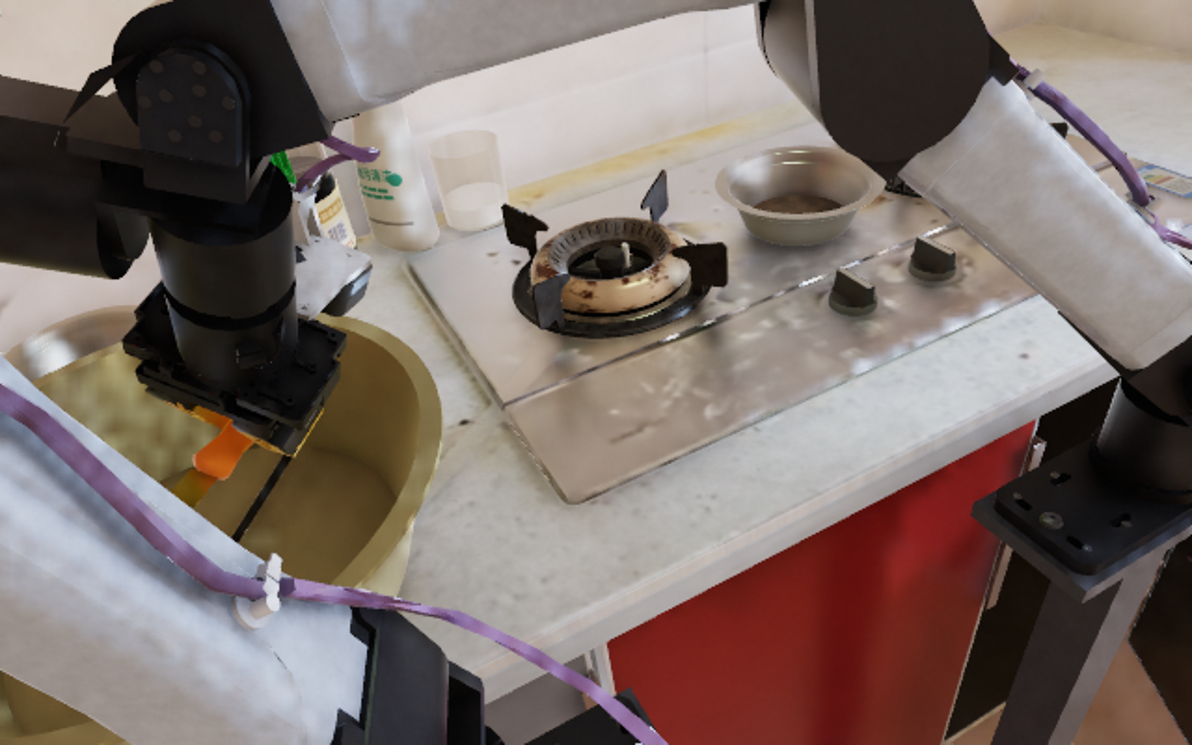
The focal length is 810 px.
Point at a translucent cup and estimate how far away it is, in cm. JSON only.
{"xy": [462, 174], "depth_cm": 85.4}
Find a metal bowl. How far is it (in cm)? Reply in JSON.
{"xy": [842, 185], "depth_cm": 82.1}
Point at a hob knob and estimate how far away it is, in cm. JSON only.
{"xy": [943, 263], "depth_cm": 70.4}
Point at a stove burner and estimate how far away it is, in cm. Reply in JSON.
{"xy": [604, 293], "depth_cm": 69.8}
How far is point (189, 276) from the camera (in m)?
0.335
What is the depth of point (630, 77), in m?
0.976
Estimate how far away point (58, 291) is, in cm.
80.9
